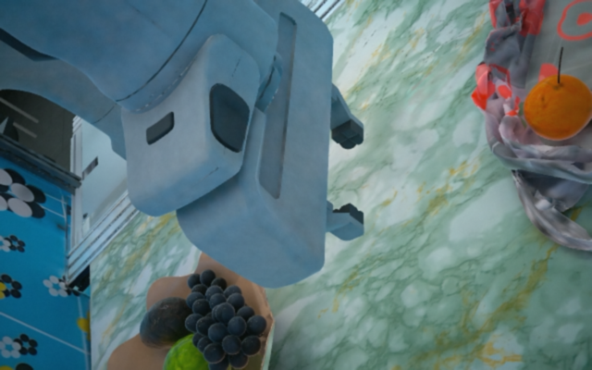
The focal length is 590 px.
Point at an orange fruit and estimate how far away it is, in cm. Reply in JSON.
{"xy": [549, 111], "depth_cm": 46.4}
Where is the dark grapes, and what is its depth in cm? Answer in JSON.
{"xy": [237, 324], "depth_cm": 55.1}
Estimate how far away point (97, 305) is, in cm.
89.9
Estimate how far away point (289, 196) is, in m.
0.310
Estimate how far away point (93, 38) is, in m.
0.264
